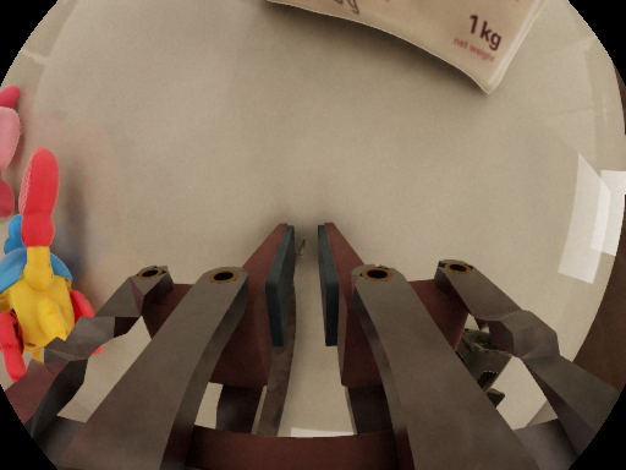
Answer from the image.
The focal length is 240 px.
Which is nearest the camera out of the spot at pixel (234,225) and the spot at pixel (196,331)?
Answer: the spot at pixel (196,331)
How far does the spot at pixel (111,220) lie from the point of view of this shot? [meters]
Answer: about 0.111 m
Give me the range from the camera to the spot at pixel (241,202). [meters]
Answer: about 0.110 m
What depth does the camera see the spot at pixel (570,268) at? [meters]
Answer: about 0.122 m
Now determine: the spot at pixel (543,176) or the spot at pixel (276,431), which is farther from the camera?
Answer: the spot at pixel (276,431)
